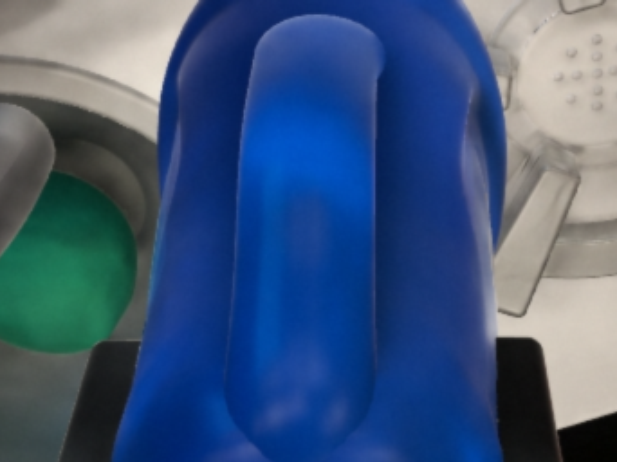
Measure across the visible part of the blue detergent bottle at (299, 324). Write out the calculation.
True size ≈ 4.0 cm
Edges: (144, 323), (497, 326)
Size in pixels = √((497 - 144)² + (326 - 323)²) = 353 px
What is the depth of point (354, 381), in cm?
11.7
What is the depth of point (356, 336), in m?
0.12
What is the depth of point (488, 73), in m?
0.17
